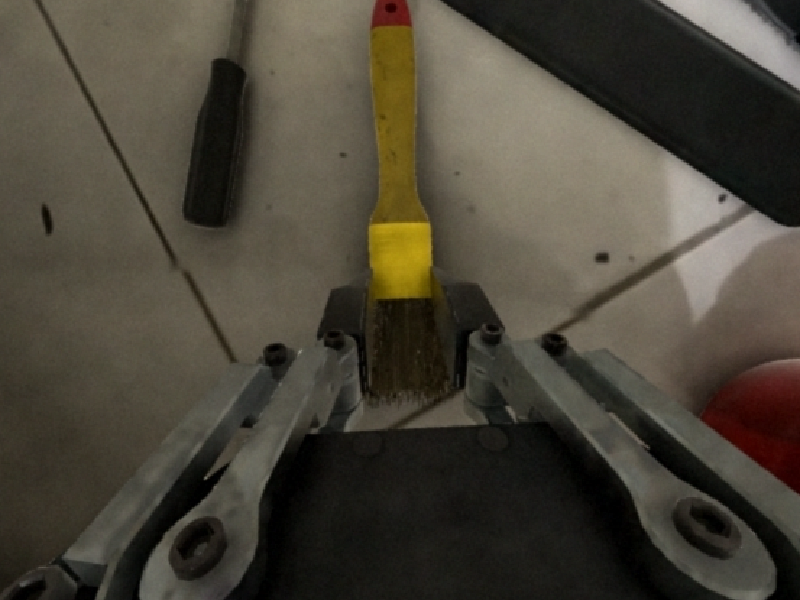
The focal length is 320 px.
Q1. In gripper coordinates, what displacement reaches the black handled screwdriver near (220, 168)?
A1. left: 0.082 m, up: 0.040 m, forward: 0.030 m

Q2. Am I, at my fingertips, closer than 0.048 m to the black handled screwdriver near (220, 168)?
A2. no

